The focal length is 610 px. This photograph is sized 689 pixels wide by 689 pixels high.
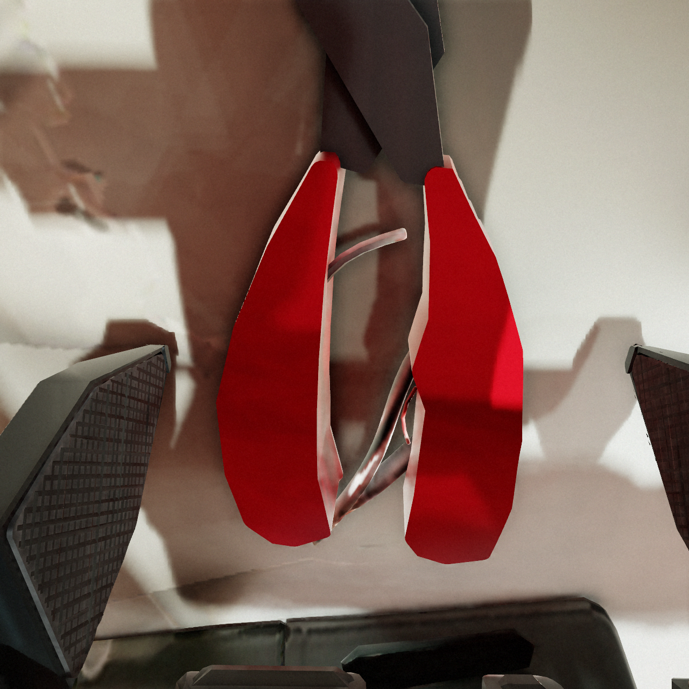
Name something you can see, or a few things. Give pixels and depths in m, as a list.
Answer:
- red handled pliers (461, 365): 0.098 m

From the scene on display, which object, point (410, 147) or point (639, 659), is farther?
point (639, 659)

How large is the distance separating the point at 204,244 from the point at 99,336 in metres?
0.031

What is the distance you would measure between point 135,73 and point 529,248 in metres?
0.069

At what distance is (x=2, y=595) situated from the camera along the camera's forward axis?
0.206 feet

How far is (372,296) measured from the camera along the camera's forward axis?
4.44 inches

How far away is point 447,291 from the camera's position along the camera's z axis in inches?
3.59

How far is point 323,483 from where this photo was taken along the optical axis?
0.121 m

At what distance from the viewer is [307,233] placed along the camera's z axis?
0.089 m

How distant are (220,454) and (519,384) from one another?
73mm

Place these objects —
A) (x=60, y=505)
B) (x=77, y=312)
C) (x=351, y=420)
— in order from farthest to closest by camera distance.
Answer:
(x=351, y=420), (x=77, y=312), (x=60, y=505)

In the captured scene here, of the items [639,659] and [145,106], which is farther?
[639,659]

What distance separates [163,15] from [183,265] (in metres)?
0.040

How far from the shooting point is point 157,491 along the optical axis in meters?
0.149

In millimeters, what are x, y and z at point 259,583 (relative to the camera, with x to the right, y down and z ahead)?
(-25, 70, 178)

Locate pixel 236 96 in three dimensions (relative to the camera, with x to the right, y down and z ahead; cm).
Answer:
(-1.6, -3.6, 8.9)

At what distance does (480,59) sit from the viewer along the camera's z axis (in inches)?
3.41

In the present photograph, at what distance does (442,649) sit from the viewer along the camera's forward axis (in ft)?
0.612
